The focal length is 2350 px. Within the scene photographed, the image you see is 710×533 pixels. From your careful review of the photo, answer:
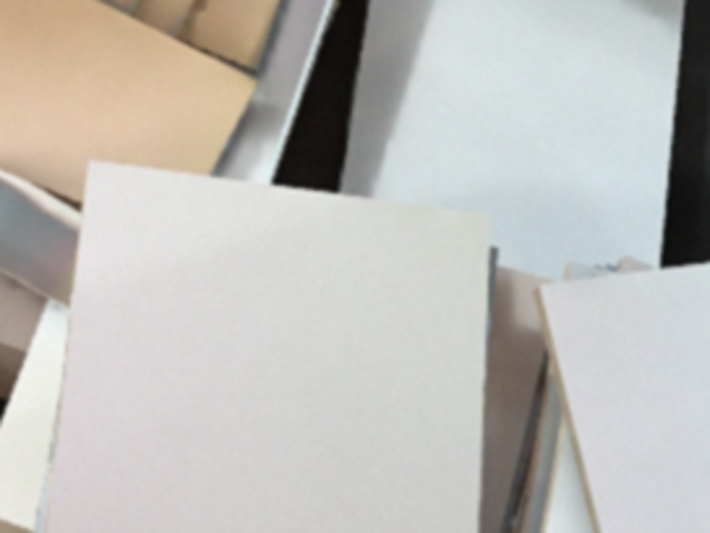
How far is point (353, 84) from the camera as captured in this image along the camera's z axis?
1757 mm

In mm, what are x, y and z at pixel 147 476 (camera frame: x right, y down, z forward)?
(-113, 115, 1278)

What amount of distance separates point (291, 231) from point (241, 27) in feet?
1.04

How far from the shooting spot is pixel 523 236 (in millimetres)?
1698

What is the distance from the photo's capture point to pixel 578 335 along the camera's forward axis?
4.566 ft

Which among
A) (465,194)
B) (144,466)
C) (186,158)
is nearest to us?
(144,466)

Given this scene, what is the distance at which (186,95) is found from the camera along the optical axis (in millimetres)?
1575

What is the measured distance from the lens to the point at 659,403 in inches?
54.57

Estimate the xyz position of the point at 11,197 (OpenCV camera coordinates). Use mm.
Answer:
(-220, -44, 1495)

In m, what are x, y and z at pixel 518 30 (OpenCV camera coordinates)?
(0.121, -0.176, 1.759)

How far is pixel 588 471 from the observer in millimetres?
1362

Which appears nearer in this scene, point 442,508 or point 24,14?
point 442,508

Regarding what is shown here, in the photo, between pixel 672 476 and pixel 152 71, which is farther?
pixel 152 71

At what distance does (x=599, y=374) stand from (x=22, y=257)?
376mm

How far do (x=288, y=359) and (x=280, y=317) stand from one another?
0.03 meters

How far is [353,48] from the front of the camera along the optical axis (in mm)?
1769

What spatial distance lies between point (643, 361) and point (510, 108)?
1.261 feet

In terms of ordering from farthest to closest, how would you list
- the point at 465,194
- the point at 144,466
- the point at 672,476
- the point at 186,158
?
1. the point at 465,194
2. the point at 186,158
3. the point at 672,476
4. the point at 144,466

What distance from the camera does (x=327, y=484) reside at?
129.7 centimetres

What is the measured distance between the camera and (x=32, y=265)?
4.898 feet

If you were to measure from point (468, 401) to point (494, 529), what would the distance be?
12.8 centimetres

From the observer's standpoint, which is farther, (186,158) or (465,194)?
(465,194)

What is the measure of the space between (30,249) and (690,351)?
41.7 centimetres
